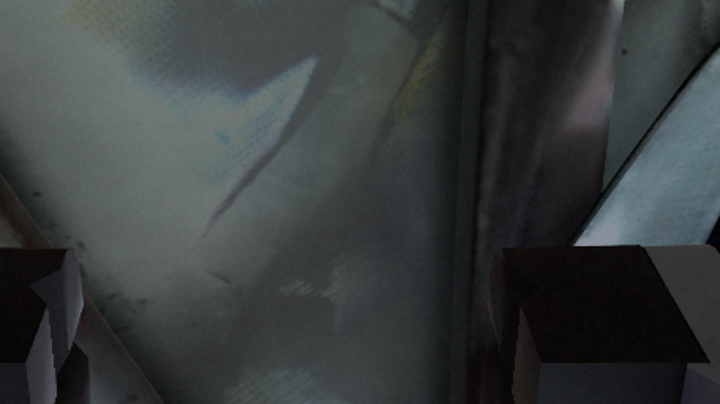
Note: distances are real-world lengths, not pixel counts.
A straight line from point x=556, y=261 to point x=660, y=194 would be 8.2 in long.
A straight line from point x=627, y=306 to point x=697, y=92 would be 8.1 in long.
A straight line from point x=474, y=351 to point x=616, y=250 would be 8.4 in long.
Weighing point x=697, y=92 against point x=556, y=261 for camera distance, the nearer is point x=556, y=261.
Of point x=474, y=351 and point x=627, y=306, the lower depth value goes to point x=627, y=306.
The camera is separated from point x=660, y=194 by 11.0 in.
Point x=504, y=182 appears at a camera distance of 10.7 in.
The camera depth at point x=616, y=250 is 3.2 in.
